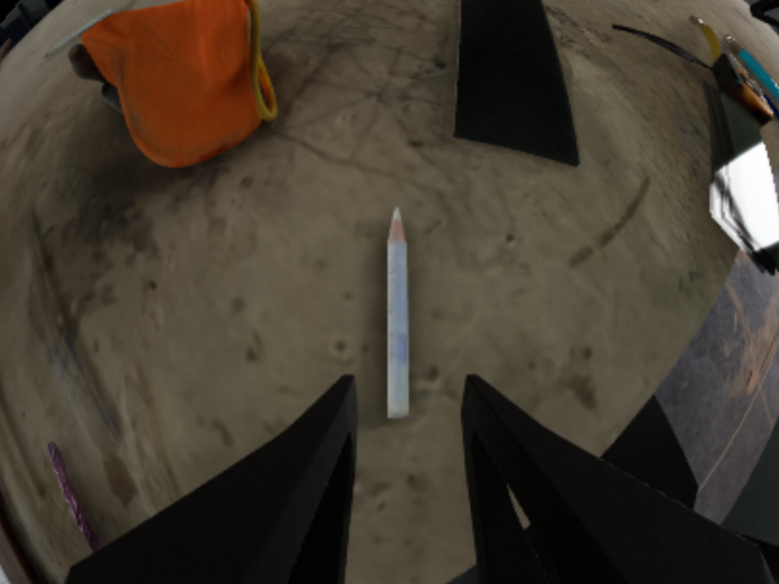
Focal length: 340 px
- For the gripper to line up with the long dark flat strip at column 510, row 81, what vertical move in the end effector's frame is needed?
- 0.10 m up.
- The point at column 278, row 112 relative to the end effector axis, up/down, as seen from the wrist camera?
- 0.08 m up.
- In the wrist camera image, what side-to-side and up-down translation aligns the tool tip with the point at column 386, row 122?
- 0.01 m left, 0.07 m up.
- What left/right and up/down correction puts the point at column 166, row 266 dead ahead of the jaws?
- 0.11 m left, 0.02 m up.
